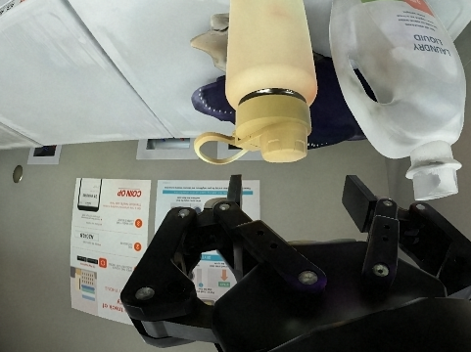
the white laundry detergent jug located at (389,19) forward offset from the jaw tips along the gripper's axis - 149 millimeters
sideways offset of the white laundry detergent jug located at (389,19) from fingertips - Right by 149 millimeters
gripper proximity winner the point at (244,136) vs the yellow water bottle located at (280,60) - The point at (244,136)
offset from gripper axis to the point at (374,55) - Right by 128 millimeters and up by 99 millimeters
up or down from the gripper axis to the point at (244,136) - Up
